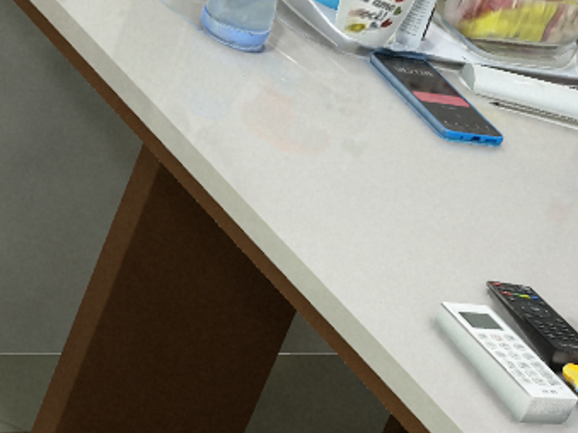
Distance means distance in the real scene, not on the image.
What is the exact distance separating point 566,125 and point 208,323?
586 mm

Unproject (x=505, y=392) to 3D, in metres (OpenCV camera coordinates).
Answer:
(0.180, 0.147, 2.011)

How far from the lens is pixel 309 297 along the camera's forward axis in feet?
6.91

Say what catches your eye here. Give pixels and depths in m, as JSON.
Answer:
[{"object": "white remote", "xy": [510, 357], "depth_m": 2.040}, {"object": "blue baby bottle", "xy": [227, 0], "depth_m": 2.491}]

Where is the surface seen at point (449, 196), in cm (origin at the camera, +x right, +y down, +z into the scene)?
(15.7, -1.9, 236.7)

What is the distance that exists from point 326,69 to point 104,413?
2.192 feet

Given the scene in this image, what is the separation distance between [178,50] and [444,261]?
0.39 meters

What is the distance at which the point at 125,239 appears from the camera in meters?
2.88

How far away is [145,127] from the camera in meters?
2.42

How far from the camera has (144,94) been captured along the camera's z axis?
231.4 centimetres

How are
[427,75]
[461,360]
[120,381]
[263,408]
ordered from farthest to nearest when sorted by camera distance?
[263,408] → [120,381] → [427,75] → [461,360]

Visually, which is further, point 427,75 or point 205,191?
point 427,75

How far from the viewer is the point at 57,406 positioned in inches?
117.40

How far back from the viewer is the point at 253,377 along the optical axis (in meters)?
3.12

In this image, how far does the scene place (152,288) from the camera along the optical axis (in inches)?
115.71

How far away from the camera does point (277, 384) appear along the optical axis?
360.7 cm

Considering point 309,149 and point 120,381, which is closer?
point 309,149

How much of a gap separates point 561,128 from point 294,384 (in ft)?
3.51
